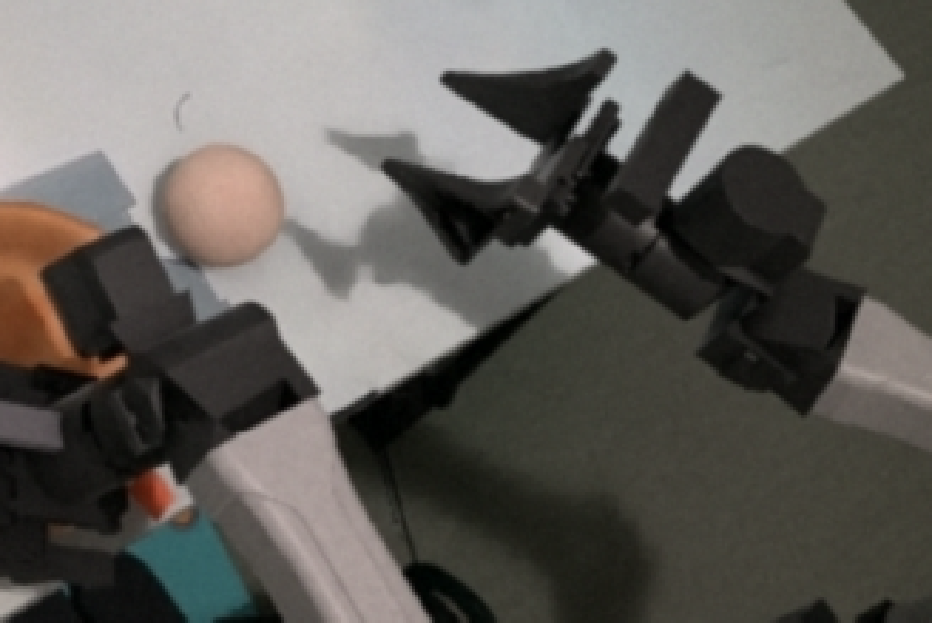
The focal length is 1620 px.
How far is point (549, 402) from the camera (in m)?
2.167
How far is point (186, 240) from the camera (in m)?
1.139
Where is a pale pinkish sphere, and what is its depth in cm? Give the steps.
Position in the image: (231, 206)
Endpoints: (161, 206), (284, 206)
Size in pixels = 284 - 161 = 123 px
Real size: about 8.6 cm
Depth = focal length * real size / size in pixels = 1620 * 8.6 / 123 = 113.3 cm
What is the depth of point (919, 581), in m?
2.240
